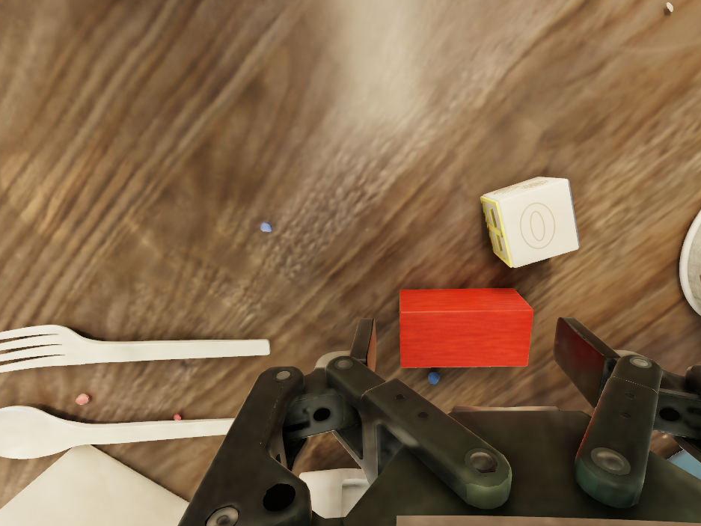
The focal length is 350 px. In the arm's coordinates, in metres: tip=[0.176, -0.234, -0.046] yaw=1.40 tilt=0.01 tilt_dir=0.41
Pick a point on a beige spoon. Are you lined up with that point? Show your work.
Beige spoon: pixel (42, 431)
Going straight down, the gripper lands at: (455, 312)
Gap right in the picture ≈ -0.249 m
Gap up in the picture ≈ -0.076 m
Picture right, in the arm's axes = (cos(yaw), sin(yaw)) = (cos(1.40), sin(1.40)) = (0.170, 0.985)
Picture up, in the arm's axes = (-sin(yaw), cos(yaw)) = (-0.985, 0.170)
Move = gap right * picture right + gap up * picture up = -0.249 * (0.170, 0.985) + (-0.076) * (-0.985, 0.170) = (0.033, -0.258) m
New position = tip + move = (0.176, -0.234) + (0.033, -0.258) = (0.209, -0.492) m
Length of the move = sqrt(0.033^2 + (-0.258)^2) = 0.260 m
Lined up (within 0.02 m)? 0.260 >= 0.02, so no
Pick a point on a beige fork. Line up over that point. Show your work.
Beige fork: pixel (75, 350)
Going straight down, the gripper lands at: (455, 312)
Gap right in the picture ≈ -0.210 m
Gap up in the picture ≈ -0.020 m
Picture right, in the arm's axes = (cos(yaw), sin(yaw)) = (cos(1.40), sin(1.40)) = (0.170, 0.985)
Picture up, in the arm's axes = (-sin(yaw), cos(yaw)) = (-0.985, 0.170)
Move = gap right * picture right + gap up * picture up = -0.210 * (0.170, 0.985) + (-0.020) * (-0.985, 0.170) = (-0.016, -0.210) m
New position = tip + move = (0.176, -0.234) + (-0.016, -0.210) = (0.160, -0.444) m
Length of the move = sqrt((-0.016)^2 + (-0.210)^2) = 0.211 m
Lined up already (within 0.02 m)? 0.211 >= 0.02, so no
